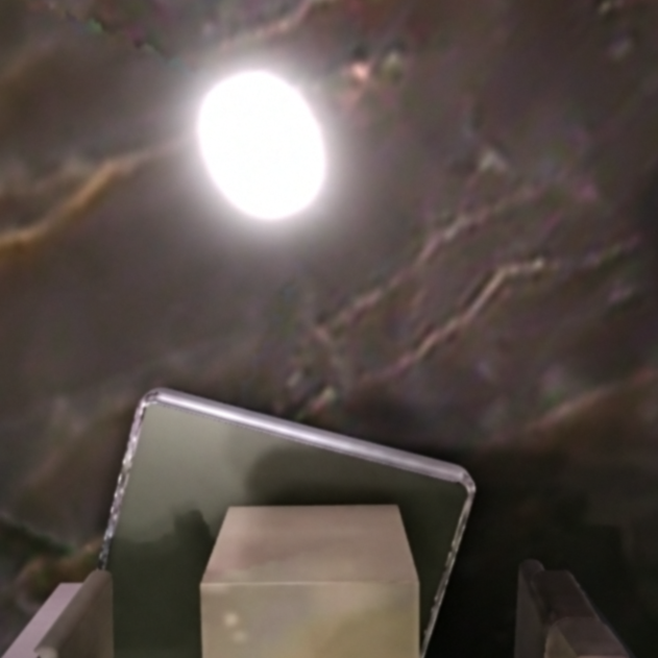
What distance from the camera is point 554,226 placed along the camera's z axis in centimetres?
22.3

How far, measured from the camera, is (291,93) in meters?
0.218

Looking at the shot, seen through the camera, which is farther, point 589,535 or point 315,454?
point 589,535

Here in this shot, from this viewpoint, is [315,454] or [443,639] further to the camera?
[443,639]

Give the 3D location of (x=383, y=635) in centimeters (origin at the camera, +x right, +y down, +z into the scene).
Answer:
(1.2, 7.0, 16.5)

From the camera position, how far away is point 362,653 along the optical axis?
16.6 cm

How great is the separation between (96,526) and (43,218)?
0.326 ft

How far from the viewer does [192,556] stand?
216 mm

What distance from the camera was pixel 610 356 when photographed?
0.228 m

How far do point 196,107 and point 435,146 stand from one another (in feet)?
0.242

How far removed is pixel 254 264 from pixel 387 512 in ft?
0.277

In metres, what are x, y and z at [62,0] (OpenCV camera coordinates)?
(-0.080, -0.099, 0.215)

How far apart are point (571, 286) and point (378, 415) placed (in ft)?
0.239

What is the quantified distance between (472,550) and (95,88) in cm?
18.7

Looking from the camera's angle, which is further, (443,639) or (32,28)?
(443,639)

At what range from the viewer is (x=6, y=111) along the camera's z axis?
21.8 cm

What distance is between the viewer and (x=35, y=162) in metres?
0.220

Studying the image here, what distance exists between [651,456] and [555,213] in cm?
8.4

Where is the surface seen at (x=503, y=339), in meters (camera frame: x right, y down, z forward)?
(0.055, 0.003, 0.227)

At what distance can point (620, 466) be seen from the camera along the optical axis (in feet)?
0.761

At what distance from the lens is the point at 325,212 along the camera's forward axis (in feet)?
0.730
